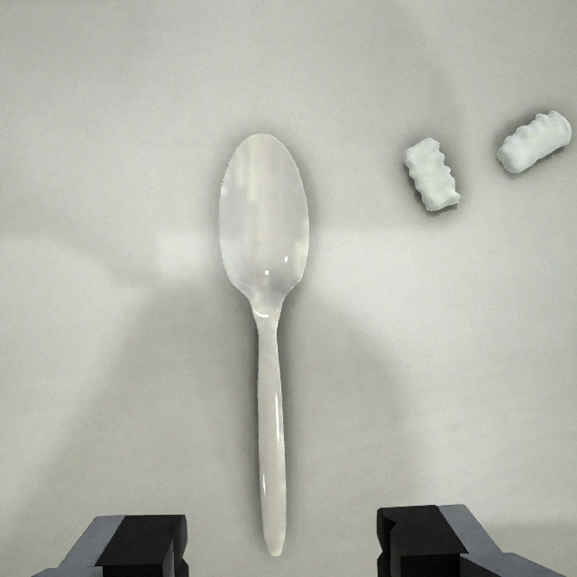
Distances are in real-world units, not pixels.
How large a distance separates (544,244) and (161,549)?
161 millimetres

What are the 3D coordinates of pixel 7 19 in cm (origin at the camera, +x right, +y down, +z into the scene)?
(-9.8, -9.4, 17.2)

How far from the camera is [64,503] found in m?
0.18

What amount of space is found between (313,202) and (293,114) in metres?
0.03

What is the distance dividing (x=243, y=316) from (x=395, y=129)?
8.6cm

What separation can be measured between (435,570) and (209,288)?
12.5 centimetres

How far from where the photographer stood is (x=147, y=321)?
177mm

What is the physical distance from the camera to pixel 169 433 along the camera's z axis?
0.585ft

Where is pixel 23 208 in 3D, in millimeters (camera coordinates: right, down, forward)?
(-93, -28, 175)

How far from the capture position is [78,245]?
17.6cm

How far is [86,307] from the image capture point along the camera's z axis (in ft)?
0.58

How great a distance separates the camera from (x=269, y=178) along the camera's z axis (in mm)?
171

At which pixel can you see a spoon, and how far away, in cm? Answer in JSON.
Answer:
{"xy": [278, 206], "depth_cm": 17.2}

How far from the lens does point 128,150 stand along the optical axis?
0.573ft

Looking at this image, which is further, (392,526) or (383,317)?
(383,317)

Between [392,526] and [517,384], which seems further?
[517,384]

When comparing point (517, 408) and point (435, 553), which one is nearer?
point (435, 553)

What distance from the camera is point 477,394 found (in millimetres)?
179
